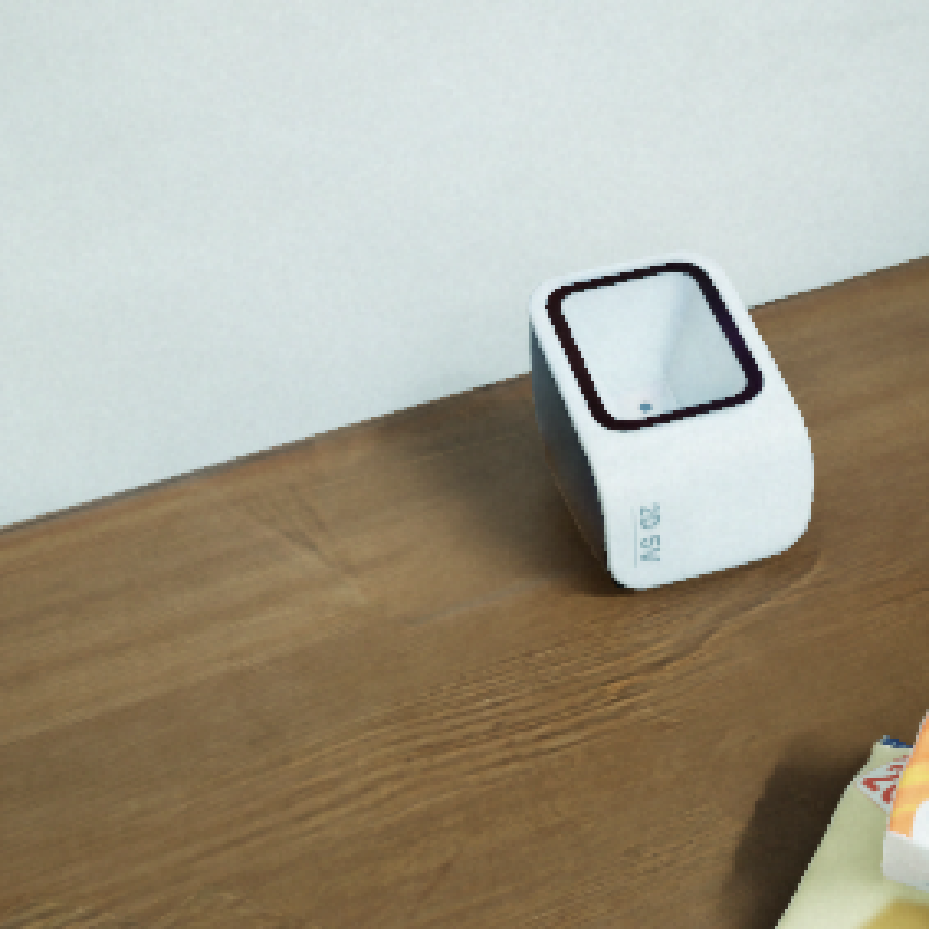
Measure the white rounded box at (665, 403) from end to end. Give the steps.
True size ~ 13.8 cm
Edge pixels: (630, 261), (708, 574)
Apparent size = sqrt((708 - 630)**2 + (574 - 261)**2) = 323 px
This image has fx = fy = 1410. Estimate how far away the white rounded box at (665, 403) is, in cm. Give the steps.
Distance = focal length * true size / apparent size = 1410 * 13.8 / 323 = 60.2 cm
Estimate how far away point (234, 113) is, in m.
0.586
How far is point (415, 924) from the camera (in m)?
0.458
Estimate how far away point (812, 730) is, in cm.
50.9
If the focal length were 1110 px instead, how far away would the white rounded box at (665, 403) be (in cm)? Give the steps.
Distance = focal length * true size / apparent size = 1110 * 13.8 / 323 = 47.4 cm
